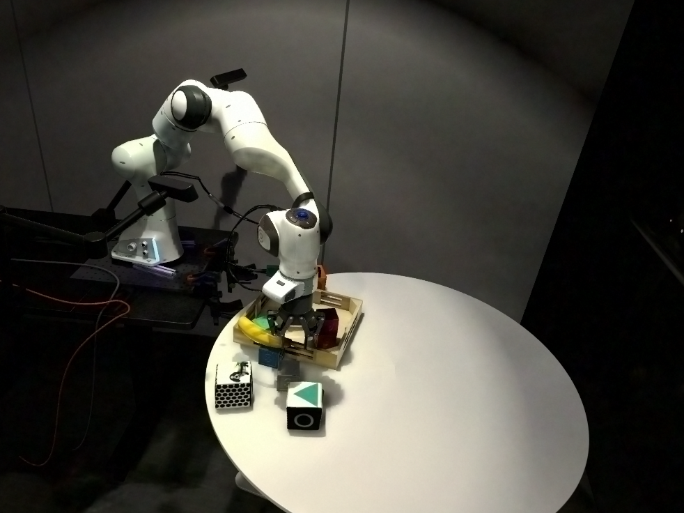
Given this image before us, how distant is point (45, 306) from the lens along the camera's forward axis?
137.0cm

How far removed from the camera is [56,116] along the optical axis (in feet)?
7.86

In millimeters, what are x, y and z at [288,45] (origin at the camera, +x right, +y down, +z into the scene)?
(-225, -890, 2048)

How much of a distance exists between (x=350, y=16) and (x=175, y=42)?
781 mm

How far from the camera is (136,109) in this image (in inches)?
90.73

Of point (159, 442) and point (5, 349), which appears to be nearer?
point (159, 442)

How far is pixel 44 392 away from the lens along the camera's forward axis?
6.752 ft

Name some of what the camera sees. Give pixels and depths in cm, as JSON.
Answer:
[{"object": "gray block", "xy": [284, 366], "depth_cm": 120.0}, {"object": "black-and-white patterned cube", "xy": [236, 393], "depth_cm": 111.2}, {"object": "yellow banana", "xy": [252, 329], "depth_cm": 125.8}]

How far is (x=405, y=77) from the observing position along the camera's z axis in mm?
2021

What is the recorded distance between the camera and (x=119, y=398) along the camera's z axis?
2.07m

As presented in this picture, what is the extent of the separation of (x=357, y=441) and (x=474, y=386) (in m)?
0.38

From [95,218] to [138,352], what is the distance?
1.742 ft

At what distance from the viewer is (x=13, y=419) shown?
1.92m

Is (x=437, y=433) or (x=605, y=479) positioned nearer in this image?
(x=437, y=433)

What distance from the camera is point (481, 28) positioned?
1.89 meters

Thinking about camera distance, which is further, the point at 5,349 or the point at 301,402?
the point at 5,349

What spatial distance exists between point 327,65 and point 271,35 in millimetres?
264

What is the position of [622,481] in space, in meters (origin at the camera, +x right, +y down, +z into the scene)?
(1.132, 0.907, 1.945)
